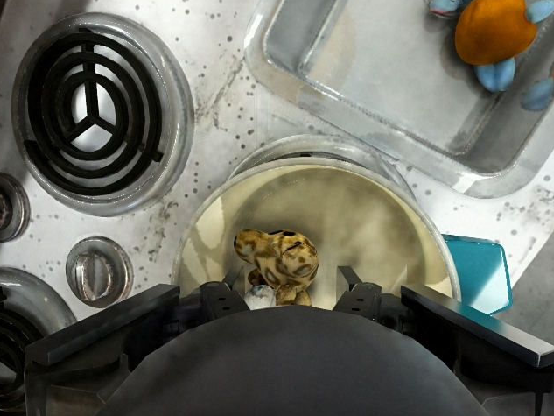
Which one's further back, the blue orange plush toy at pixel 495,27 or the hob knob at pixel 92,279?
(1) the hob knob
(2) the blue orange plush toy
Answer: 1
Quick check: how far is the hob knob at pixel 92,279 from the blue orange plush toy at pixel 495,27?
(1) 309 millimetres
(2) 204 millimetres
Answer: 1
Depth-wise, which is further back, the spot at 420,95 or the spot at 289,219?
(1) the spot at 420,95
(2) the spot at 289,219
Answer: 1
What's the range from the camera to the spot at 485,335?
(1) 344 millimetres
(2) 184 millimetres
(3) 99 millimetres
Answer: 3
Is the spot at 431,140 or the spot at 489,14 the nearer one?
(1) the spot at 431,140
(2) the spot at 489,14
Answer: 2
